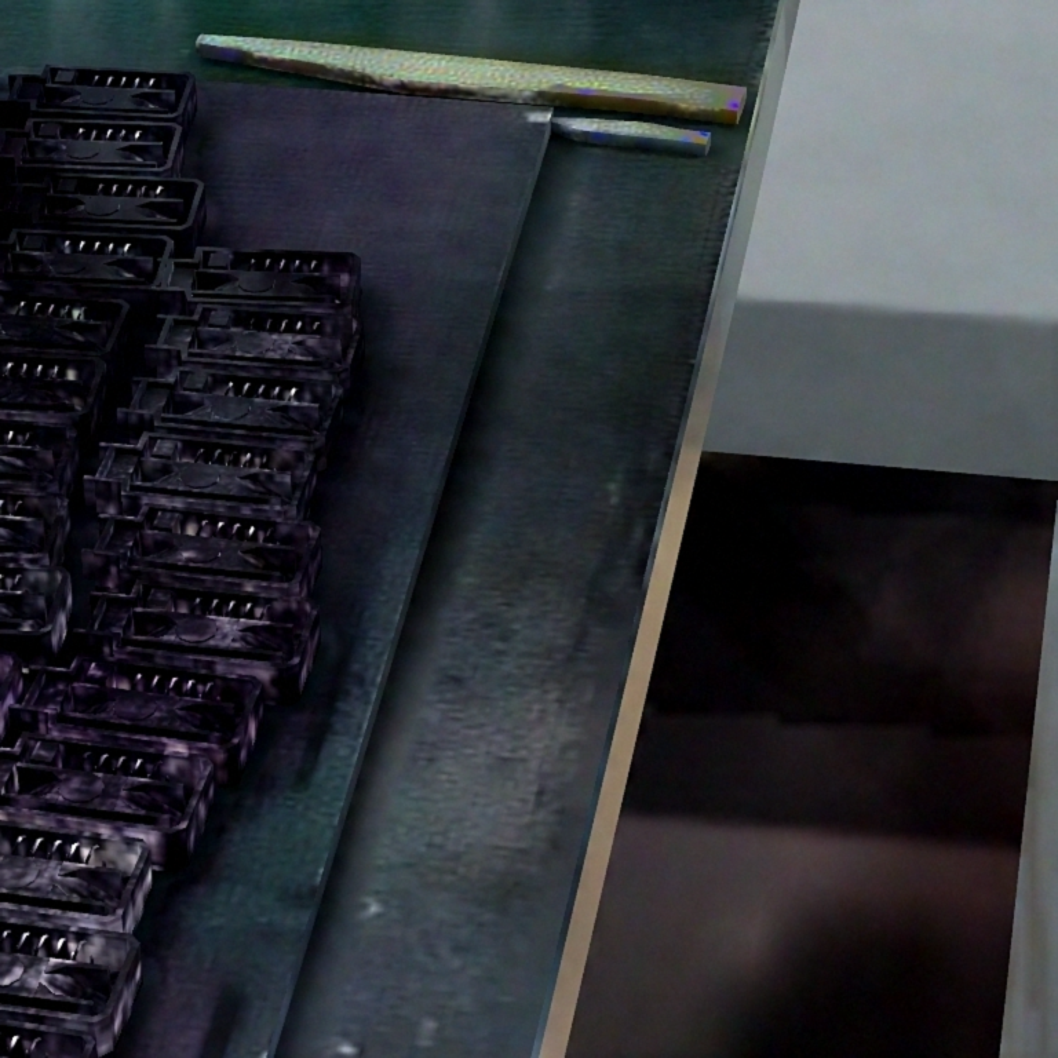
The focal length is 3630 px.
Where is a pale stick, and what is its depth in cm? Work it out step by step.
Position in the image: (441, 79)
Opposite edges: (195, 51), (743, 105)
Span in the image = √((743 − 195)² + (105 − 51)²) = 551 px
Real span ≈ 10.9 cm
Distance from the camera = focal length × real span / span in the image = 3630 × 10.9 / 551 = 71.8 cm
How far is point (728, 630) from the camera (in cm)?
116.2
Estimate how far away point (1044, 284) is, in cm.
207.4
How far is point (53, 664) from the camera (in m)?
0.553
